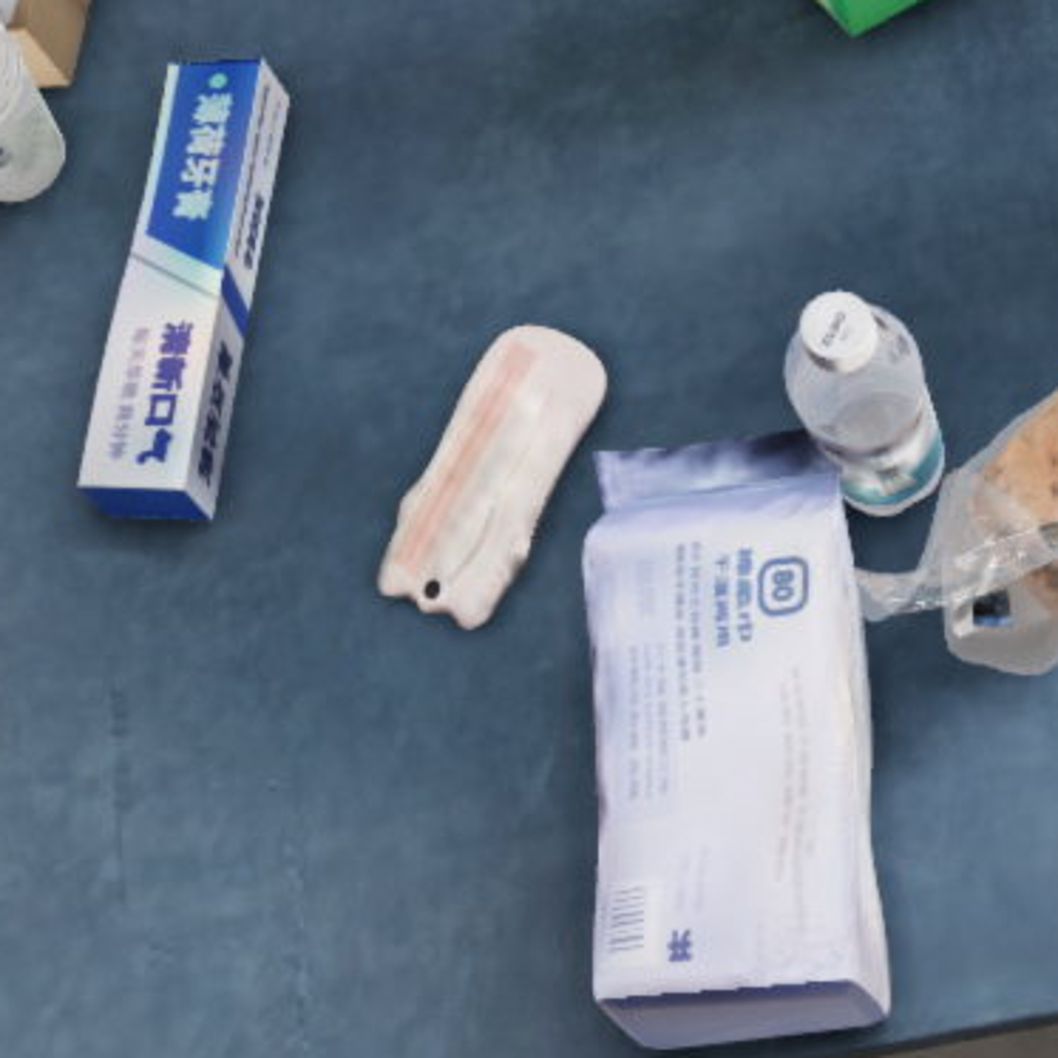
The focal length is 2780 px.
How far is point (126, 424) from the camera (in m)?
1.315
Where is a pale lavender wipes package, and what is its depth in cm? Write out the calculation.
Pixel: (747, 863)
Endpoints: (704, 443), (745, 1040)
Size in the image = √((745 - 704)² + (1040 - 443)²) = 598 px
Physical size ≈ 25.0 cm
Distance = focal length · physical size / size in the image = 2780 · 25.0 / 598 = 116.2 cm
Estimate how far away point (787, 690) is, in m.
1.131
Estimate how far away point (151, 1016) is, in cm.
122.9
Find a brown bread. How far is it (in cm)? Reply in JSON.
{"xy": [1002, 594], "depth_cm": 115.0}
